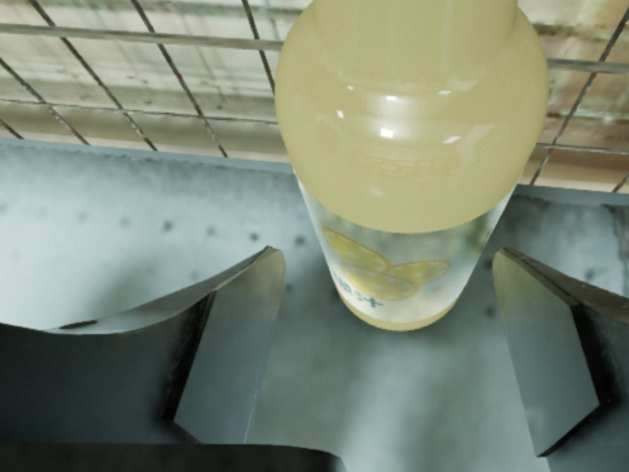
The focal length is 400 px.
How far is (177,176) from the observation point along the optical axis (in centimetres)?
25.0

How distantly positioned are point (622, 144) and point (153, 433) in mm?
332

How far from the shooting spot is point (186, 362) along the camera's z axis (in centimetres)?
9.0

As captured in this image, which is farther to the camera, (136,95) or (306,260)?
(136,95)

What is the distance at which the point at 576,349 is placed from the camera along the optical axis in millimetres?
77

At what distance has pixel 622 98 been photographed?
0.23 m

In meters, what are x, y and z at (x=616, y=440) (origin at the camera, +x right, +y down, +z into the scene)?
(0.057, 0.039, 0.069)

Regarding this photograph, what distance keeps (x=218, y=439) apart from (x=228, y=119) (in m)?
0.19

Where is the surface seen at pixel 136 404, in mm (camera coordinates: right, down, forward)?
(-29, 29, 75)

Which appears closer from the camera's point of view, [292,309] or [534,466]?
[534,466]

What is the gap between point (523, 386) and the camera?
112 mm

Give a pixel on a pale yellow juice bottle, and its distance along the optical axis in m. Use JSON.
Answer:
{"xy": [423, 71], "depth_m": 0.065}

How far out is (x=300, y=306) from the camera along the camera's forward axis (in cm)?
20.2

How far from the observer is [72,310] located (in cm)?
22.2

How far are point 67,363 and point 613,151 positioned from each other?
0.25 m

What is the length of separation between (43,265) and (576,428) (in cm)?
25.2

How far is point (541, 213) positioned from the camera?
200 mm

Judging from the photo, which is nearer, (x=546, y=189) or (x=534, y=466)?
(x=534, y=466)
